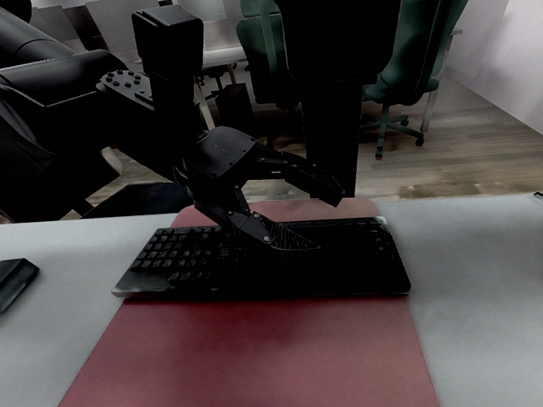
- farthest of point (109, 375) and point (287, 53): Point (287, 53).
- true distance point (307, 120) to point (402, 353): 516mm.
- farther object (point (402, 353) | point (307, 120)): Point (307, 120).
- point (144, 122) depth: 267mm.
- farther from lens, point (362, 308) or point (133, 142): Point (362, 308).
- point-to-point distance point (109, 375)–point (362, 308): 343mm.
